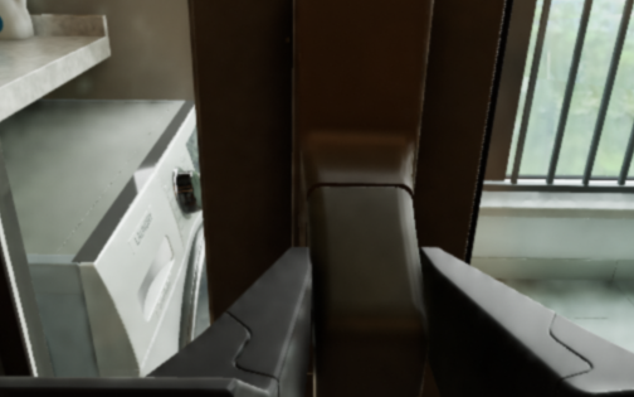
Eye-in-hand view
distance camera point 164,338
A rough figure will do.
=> 65 centimeters
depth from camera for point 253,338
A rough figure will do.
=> 7 centimeters
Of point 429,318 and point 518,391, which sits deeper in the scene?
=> Point 429,318
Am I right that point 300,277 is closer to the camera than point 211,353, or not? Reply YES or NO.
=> NO
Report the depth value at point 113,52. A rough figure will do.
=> 108 centimeters
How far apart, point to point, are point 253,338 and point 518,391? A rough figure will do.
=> 3 centimeters
